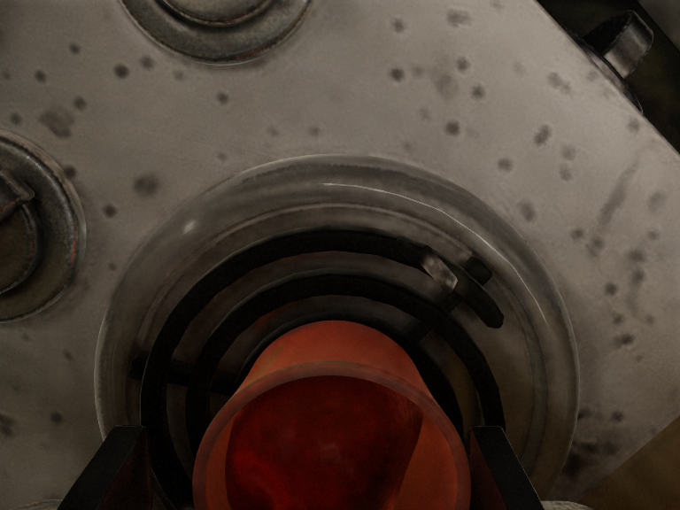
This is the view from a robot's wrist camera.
What do the fingertips have to move, sideways, up/down and forward/back, to reach the spot at pixel 235,239? Use millimetres. Count left and down and forward as positive.
[20, -41, 30]
What do the fingertips have to move, sideways, up/down and forward/back, to reach the spot at pixel 21,162? Use millimetres. Positive means left and down and forward.
[75, -61, 31]
What do the fingertips have to move, sideways, up/down and forward/back, to reach the spot at pixel 629,470? Use millimetres. Use signs: + is left and down and forward.
[-90, 28, 33]
